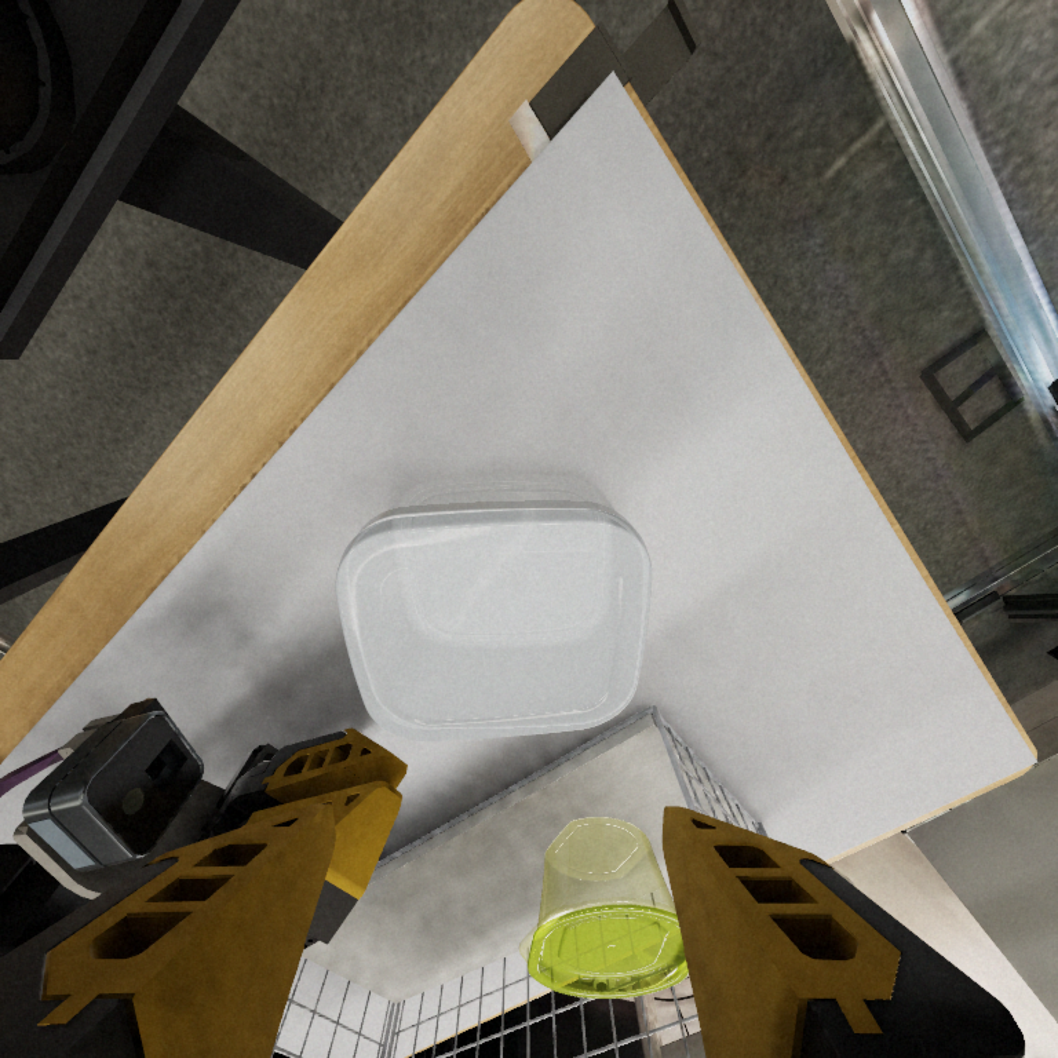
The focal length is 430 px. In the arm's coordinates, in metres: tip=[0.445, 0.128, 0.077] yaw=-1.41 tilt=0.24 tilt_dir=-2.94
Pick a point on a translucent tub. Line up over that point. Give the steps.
Translucent tub: at (608, 861)
Going straight down, the gripper lands at: (507, 659)
Error right in the picture ≈ 0.060 m
Error up in the picture ≈ -0.175 m
Picture right, in the arm's axes = (cos(yaw), sin(yaw)) = (cos(-1.41), sin(-1.41)) = (0.160, -0.987)
Picture up, in the arm's axes = (-sin(yaw), cos(yaw)) = (0.987, 0.160)
Move = error right × picture right + error up × picture up = 0.060 × (0.160, -0.987) + (-0.175) × (0.987, 0.160) = (-0.163, -0.087) m
Goal = tip + move = (0.445, 0.128) + (-0.163, -0.087) = (0.282, 0.041) m
Length of the move = √((-0.163)² + (-0.087)²) = 0.185 m
Lined up before moving (within 0.02 m)? 0.185 ≥ 0.02, so no
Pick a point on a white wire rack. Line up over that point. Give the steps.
White wire rack: at (486, 852)
Going straight down, the gripper lands at: (507, 659)
Error right in the picture ≈ -0.021 m
Error up in the picture ≈ -0.219 m
Picture right, in the arm's axes = (cos(yaw), sin(yaw)) = (cos(-1.41), sin(-1.41)) = (0.160, -0.987)
Picture up, in the arm's axes = (-sin(yaw), cos(yaw)) = (0.987, 0.160)
Move = error right × picture right + error up × picture up = -0.021 × (0.160, -0.987) + (-0.219) × (0.987, 0.160) = (-0.220, -0.014) m
Goal = tip + move = (0.445, 0.128) + (-0.220, -0.014) = (0.225, 0.114) m
Length of the move = √((-0.220)² + (-0.014)²) = 0.220 m
Lined up before moving (within 0.02 m)? 0.220 ≥ 0.02, so no
